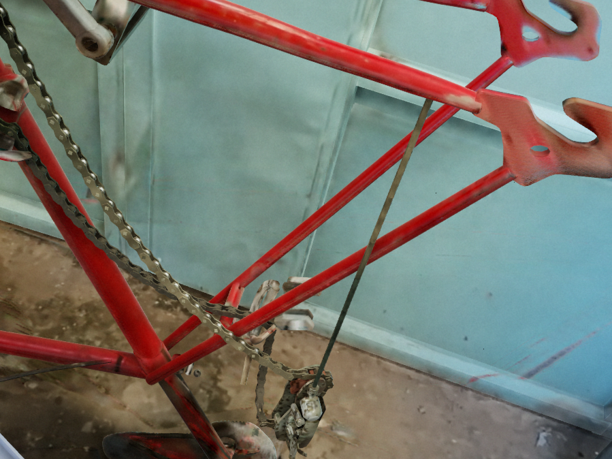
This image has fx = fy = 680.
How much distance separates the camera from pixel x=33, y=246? Roughly 108.8 centimeters.
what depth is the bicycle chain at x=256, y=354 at I'd say 56.5 centimeters.
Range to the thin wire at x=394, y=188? The depth is 40.5 centimeters.
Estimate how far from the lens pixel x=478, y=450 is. 99.0 centimeters from the camera.
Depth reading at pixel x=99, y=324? Somewhere near 101.5 centimeters.
